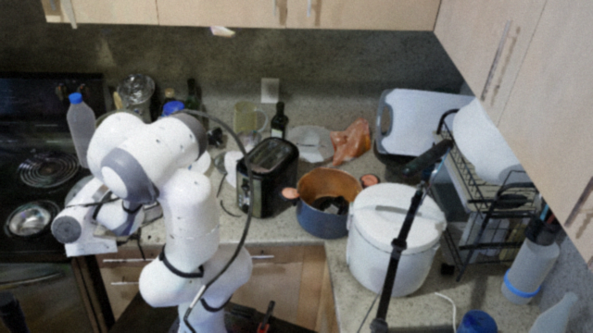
Operator: Depth of the spot at (380, 41) from the viewer?
Robot: 1.9 metres
Operator: Depth of the spot at (233, 283) from the viewer?
Robot: 1.1 metres
Operator: Depth of the spot at (284, 60) from the viewer?
Robot: 1.9 metres
Operator: Depth of the spot at (509, 139) from the viewer?
Robot: 1.1 metres
